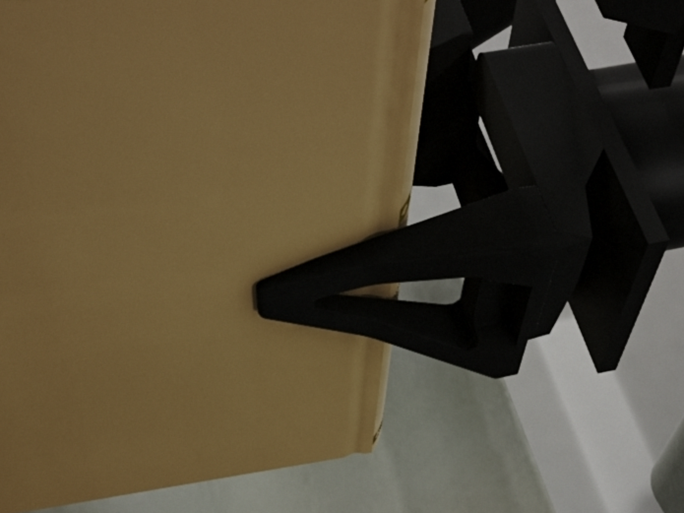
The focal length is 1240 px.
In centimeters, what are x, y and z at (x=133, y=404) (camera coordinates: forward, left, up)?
(37.3, 6.3, -4.5)

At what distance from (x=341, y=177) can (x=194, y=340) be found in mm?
76

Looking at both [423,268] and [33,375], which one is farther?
[33,375]

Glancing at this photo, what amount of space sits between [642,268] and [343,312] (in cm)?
8.2

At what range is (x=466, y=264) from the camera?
31.9 cm

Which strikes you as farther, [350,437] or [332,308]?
[350,437]

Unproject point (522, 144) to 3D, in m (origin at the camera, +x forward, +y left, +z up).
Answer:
(0.329, -0.048, 0.030)

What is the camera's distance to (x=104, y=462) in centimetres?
39.9

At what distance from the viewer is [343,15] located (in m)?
0.26

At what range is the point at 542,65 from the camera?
0.35 m

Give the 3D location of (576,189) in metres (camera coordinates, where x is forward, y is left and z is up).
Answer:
(0.326, -0.062, 0.018)

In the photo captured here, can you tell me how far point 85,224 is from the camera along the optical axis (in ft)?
0.98

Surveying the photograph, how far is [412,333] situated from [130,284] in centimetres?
8.1

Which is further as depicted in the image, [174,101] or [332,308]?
[332,308]

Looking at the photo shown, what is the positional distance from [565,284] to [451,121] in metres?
0.07

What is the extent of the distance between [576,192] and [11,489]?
0.683 feet

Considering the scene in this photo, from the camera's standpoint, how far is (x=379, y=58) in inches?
10.82

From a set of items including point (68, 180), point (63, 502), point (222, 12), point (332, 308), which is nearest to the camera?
point (222, 12)

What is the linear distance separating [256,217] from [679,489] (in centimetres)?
118.1

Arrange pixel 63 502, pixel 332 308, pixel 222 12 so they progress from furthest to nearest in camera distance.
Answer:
pixel 63 502, pixel 332 308, pixel 222 12

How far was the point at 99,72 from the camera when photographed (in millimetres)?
261

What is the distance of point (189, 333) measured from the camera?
34.8cm

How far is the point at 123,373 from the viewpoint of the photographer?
1.175 ft
